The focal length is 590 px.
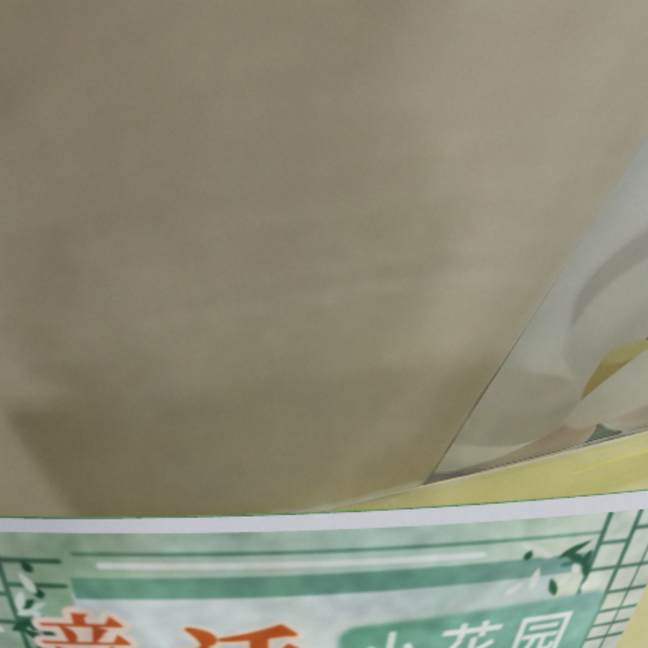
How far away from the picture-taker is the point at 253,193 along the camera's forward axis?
0.140m

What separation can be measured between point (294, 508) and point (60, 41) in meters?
0.295

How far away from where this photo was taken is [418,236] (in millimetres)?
172

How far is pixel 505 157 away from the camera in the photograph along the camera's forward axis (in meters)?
0.154

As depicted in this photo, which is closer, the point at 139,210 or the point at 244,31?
the point at 244,31

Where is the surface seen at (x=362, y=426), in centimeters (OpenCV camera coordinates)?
(1.8, 4.8, 27.3)

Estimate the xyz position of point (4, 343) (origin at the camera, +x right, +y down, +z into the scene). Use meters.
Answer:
(-0.093, 0.003, 0.154)

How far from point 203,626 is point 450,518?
7.0 centimetres

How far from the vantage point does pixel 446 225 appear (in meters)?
0.172

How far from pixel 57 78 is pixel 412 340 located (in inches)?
6.25

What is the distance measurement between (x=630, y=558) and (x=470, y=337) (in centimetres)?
11.2

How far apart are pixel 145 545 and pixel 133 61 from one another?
0.104 metres

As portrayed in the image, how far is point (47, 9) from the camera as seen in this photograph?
0.291ft

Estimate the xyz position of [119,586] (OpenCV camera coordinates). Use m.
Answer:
(-0.051, 0.062, 0.126)

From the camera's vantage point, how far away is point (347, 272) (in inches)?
6.93

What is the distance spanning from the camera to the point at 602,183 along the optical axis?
0.176m

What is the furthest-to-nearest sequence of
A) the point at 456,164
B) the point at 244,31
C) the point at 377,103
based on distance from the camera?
the point at 456,164
the point at 377,103
the point at 244,31

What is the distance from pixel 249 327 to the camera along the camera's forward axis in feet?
0.598

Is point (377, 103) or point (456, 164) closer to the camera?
point (377, 103)

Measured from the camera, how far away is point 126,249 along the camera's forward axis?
14.1 centimetres

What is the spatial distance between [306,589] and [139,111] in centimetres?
11.7

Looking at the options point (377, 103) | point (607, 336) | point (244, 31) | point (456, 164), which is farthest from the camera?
point (607, 336)
